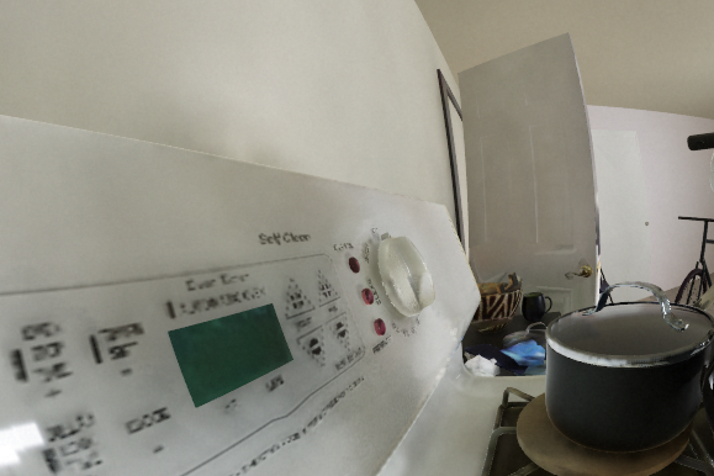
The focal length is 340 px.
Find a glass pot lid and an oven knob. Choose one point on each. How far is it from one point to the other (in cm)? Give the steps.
Glass pot lid: pixel (614, 334), depth ~ 21.0 cm
Oven knob: pixel (408, 296), depth ~ 19.8 cm
Offset in the image plane ~ 17.8 cm
Depth offset = 21.0 - 19.8 = 1.2 cm
Distance = sqrt(offset in the image plane**2 + depth offset**2) = sqrt(17.8**2 + 1.2**2) = 17.8 cm
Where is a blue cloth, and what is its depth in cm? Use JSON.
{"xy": [525, 350], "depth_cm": 88.0}
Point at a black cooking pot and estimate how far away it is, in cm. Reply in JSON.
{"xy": [673, 390], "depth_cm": 15.0}
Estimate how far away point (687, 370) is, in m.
0.149
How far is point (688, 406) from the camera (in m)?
0.147
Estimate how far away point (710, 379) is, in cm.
11.9
